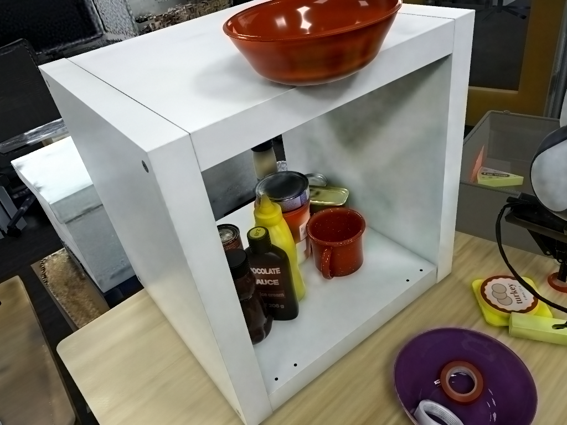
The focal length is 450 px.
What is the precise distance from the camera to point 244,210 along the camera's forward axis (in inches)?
36.32

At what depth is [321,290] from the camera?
0.709 m

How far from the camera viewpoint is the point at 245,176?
3.866ft

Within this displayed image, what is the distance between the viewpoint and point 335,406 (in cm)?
59.2

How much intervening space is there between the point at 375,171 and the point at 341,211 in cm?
8.6

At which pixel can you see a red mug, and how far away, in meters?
(343,224), 0.759 meters

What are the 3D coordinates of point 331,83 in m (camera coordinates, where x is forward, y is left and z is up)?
(0.426, -0.045, 0.123)

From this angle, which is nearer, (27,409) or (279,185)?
(279,185)

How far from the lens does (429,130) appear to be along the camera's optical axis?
0.598 metres

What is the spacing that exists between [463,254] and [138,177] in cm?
59.0

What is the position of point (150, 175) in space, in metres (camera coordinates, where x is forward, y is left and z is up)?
(0.367, 0.109, 0.030)

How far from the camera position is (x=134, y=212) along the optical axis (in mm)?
522

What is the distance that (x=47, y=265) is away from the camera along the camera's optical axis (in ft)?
4.079

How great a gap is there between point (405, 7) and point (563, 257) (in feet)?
1.387

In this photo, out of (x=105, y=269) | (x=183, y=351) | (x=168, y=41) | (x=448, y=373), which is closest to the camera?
(x=448, y=373)

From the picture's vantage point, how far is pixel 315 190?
2.607 feet

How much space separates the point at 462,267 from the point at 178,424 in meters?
0.508

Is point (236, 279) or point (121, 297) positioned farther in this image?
point (121, 297)
